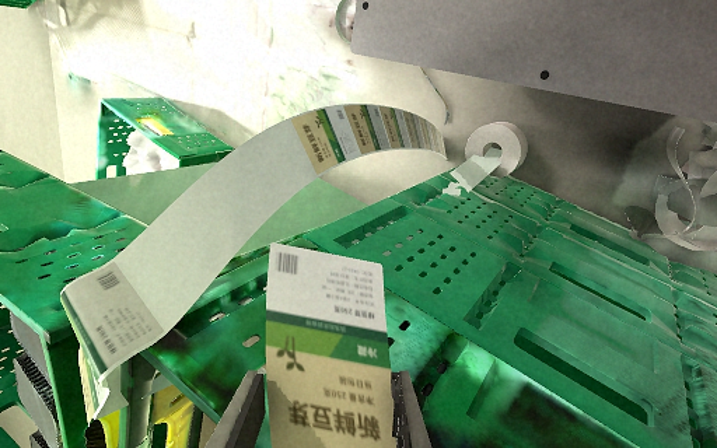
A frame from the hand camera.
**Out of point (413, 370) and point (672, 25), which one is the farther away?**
point (672, 25)

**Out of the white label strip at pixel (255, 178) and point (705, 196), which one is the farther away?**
point (705, 196)

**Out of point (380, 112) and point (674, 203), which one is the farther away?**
point (674, 203)

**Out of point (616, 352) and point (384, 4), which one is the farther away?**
point (384, 4)

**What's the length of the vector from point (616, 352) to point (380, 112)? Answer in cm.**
about 37.4 centimeters

